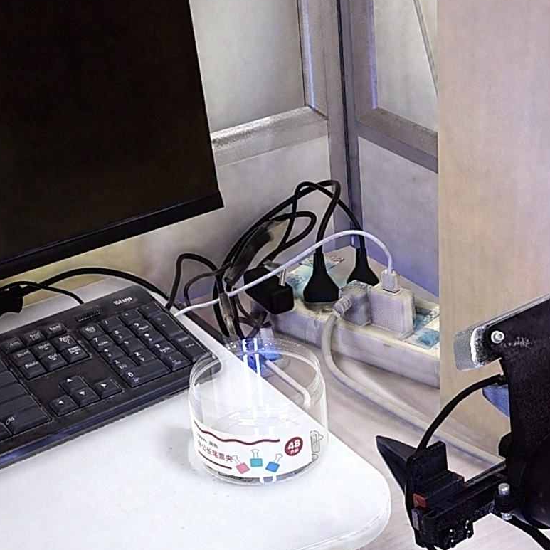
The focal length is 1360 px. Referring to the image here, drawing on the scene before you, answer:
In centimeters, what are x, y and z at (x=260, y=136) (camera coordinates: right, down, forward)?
(-1.4, -13.9, 136.3)

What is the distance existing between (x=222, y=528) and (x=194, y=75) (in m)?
0.408

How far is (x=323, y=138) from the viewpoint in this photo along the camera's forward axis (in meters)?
1.406

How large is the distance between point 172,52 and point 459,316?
0.327 metres

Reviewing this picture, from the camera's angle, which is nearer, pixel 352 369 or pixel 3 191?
pixel 3 191

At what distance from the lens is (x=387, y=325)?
4.046 ft

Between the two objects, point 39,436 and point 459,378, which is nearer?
point 39,436

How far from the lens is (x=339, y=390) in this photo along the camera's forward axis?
1.212 metres

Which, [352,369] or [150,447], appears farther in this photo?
[352,369]

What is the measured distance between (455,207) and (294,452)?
0.778 feet

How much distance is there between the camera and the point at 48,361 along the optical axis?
1.118m

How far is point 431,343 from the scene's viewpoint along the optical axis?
1208mm

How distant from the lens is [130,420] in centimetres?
108.3

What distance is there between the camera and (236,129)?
4.439 feet

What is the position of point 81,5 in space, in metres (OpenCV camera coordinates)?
(-0.155, -0.216, 1.093)

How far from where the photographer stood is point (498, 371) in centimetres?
108.1

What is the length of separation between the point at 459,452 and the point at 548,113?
0.311m
